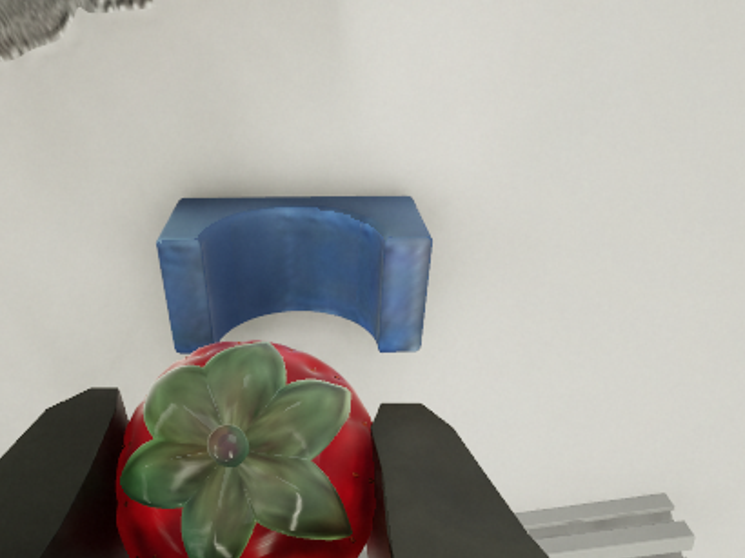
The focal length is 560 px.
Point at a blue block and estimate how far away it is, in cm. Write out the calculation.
Location: (218, 282)
Endpoints: (161, 275), (428, 273)
Span in pixels = √((428 - 161)² + (275 - 273)²) = 267 px
Actual span ≈ 5.9 cm
Depth = focal length × actual span / span in pixels = 560 × 5.9 / 267 = 12.4 cm
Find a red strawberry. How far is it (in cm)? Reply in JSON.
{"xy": [224, 522], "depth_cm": 6.9}
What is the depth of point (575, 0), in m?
0.121
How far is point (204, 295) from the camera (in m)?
0.127
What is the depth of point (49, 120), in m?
0.134
